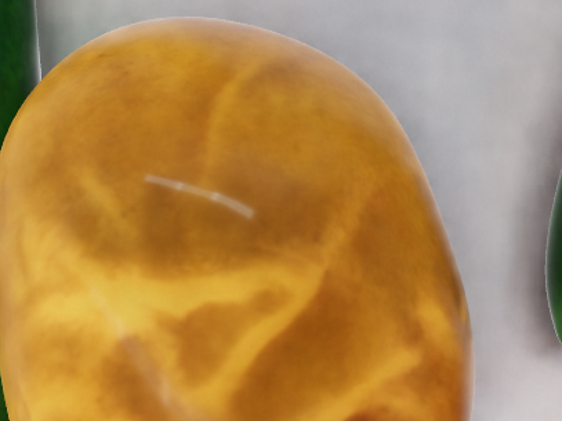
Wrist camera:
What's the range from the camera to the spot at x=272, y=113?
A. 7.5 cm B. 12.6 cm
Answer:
B. 12.6 cm
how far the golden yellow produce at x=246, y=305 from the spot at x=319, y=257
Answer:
1.1 cm
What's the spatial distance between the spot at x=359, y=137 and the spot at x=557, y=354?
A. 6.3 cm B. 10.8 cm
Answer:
A. 6.3 cm
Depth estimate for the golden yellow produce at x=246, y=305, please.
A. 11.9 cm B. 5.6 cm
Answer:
A. 11.9 cm
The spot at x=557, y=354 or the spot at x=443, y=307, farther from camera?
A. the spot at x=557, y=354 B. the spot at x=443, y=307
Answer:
A. the spot at x=557, y=354
